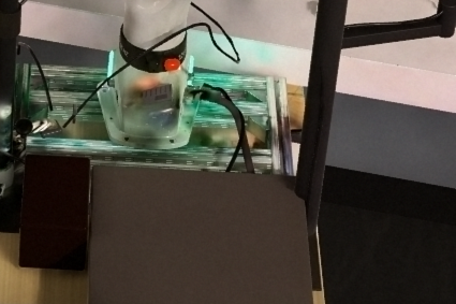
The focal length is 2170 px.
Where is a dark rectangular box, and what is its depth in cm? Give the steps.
Position in the image: (64, 239)
Opposite edges: (51, 268), (57, 155)
Apparent span = √((57 - 51)² + (268 - 155)²) = 113 px
Physical span ≈ 19.6 cm
Depth = focal length · physical span / apparent span = 2170 · 19.6 / 113 = 376.4 cm
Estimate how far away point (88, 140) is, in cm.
381.4
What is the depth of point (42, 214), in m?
3.555
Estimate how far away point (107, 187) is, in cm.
364.1
